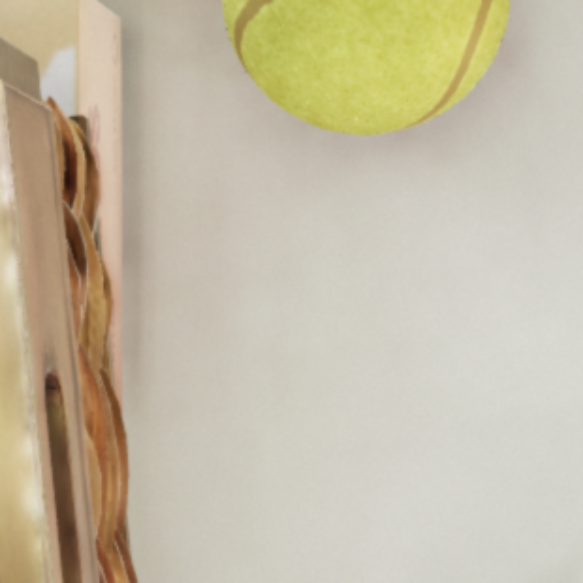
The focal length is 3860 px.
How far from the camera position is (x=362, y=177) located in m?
0.91

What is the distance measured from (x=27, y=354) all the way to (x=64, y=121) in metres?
0.09

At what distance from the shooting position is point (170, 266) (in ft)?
2.98

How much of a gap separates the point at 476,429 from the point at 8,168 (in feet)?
0.67

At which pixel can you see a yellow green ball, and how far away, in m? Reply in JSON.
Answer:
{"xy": [369, 25], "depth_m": 0.826}

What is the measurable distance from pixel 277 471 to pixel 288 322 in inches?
1.37

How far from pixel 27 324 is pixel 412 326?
0.19m

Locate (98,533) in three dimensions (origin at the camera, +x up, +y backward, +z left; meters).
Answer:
(-0.050, -0.799, 0.040)

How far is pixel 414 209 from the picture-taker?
90.4cm

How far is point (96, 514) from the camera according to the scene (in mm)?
783

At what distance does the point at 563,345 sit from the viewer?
2.940ft

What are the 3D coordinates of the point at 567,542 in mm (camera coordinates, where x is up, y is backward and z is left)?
(-58, -893, -64)

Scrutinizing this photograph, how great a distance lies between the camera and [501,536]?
896 mm

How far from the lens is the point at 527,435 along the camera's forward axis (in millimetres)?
897

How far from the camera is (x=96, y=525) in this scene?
78.3cm
